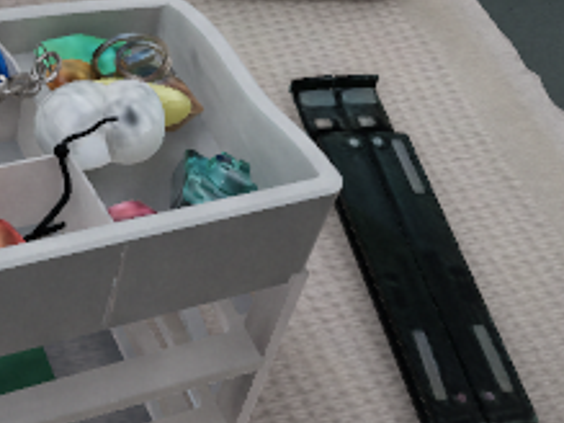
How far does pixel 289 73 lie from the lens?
88.0cm

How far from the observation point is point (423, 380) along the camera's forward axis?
71.9 centimetres

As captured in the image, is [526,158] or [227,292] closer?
[227,292]

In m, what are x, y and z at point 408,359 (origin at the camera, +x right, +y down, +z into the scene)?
(0.070, 0.083, 0.730)

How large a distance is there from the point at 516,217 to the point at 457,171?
49 millimetres

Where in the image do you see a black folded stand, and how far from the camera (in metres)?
(441, 326), 0.747 metres

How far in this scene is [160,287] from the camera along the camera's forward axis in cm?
47.4

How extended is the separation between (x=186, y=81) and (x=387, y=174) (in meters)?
0.277

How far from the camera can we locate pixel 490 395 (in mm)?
723

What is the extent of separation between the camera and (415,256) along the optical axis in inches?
30.62

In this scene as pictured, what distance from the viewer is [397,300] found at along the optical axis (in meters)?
0.752

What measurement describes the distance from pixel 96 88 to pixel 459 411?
31.9 cm

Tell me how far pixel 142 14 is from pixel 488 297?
0.322 m

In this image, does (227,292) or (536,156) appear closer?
(227,292)

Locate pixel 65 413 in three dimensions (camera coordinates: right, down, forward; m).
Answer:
(-0.087, 0.081, 0.512)

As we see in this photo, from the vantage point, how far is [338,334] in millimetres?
747

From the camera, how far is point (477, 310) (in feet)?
2.499

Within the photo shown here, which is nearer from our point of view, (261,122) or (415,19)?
(261,122)
